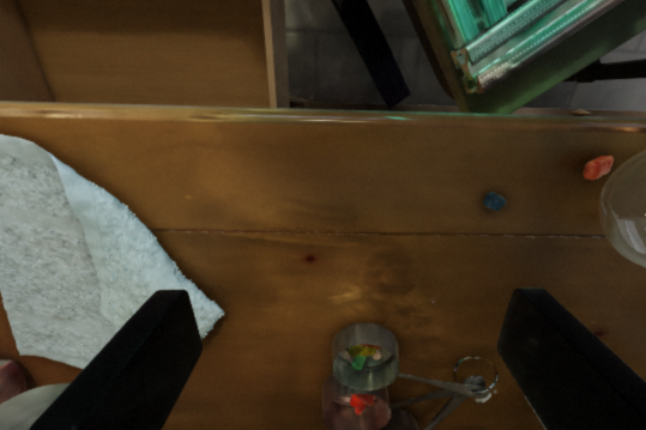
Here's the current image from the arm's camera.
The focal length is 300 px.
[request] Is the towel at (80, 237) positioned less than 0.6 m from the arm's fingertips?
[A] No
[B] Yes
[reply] B
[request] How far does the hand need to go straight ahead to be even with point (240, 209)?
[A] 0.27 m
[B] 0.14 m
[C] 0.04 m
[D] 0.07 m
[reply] B
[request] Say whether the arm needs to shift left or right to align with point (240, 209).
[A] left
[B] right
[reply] A
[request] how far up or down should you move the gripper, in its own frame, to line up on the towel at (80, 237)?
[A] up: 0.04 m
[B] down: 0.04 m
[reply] B
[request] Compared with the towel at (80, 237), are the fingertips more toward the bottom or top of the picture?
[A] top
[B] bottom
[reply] B
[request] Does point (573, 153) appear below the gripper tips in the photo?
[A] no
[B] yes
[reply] A
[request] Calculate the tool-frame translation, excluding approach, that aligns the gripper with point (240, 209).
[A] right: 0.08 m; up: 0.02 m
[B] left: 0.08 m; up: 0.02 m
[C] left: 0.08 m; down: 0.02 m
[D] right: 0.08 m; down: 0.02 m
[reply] C
